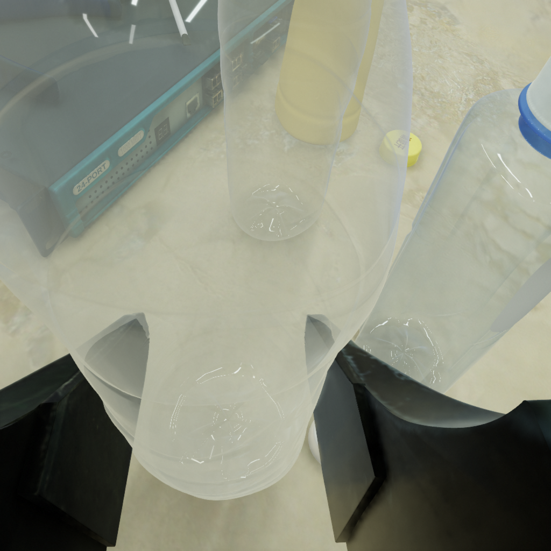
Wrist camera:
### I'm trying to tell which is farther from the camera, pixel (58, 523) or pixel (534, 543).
pixel (58, 523)

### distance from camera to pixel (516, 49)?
18.3 inches

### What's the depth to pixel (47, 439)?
3.0 inches

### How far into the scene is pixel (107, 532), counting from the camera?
4.3 inches

